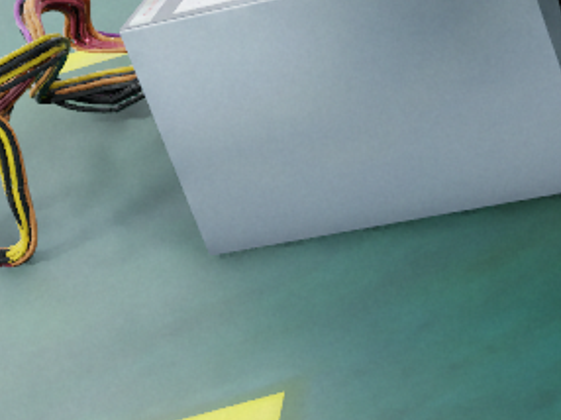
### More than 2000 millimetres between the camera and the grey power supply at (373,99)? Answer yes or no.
no

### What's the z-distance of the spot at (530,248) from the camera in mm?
931

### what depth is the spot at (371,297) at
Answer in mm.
939

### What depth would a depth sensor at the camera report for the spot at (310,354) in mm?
918

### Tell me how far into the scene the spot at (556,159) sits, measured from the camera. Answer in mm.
951

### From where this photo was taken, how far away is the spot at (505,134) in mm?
953

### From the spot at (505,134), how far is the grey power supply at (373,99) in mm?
44

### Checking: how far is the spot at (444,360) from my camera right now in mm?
883

